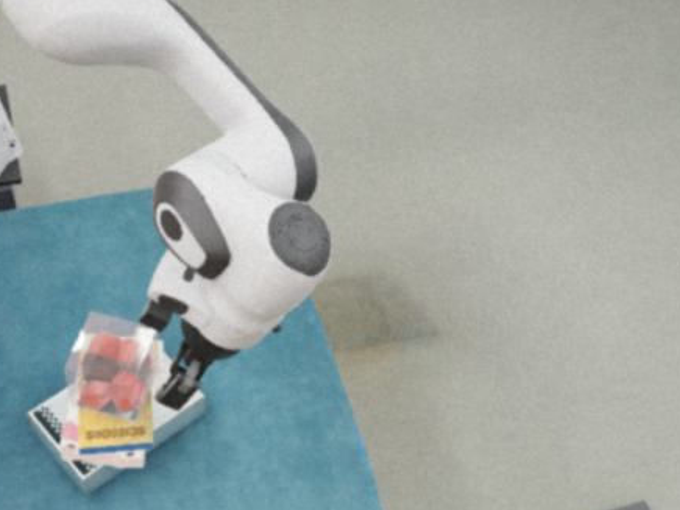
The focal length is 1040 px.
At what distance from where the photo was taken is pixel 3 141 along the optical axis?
1.60 meters

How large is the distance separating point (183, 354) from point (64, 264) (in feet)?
1.58

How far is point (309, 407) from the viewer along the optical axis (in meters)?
1.45

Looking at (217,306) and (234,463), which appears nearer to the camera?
(217,306)

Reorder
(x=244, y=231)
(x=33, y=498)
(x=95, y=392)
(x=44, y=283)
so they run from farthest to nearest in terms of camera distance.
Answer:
(x=44, y=283)
(x=33, y=498)
(x=95, y=392)
(x=244, y=231)

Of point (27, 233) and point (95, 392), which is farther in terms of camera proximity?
point (27, 233)

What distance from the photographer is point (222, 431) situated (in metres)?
1.42

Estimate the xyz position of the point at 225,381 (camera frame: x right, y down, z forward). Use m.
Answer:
(-0.160, 0.177, 1.463)

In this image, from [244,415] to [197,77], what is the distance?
555mm

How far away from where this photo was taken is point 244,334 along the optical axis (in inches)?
40.85

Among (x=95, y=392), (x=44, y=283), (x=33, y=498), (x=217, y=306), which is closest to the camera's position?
(x=217, y=306)

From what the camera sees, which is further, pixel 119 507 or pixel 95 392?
pixel 119 507

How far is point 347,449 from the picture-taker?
1423 millimetres

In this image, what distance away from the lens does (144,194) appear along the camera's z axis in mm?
1636

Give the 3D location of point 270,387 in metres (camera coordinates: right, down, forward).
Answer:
(-0.098, 0.186, 1.465)

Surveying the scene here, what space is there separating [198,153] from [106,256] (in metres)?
0.60

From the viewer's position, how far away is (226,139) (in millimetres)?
1024

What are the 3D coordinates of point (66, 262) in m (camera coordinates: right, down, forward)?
(-0.400, 0.012, 1.546)

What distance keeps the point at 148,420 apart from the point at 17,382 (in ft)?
0.77

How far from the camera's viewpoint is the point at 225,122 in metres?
1.07

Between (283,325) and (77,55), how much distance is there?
626mm

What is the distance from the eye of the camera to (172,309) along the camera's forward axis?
41.42 inches

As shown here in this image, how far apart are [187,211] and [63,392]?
511mm
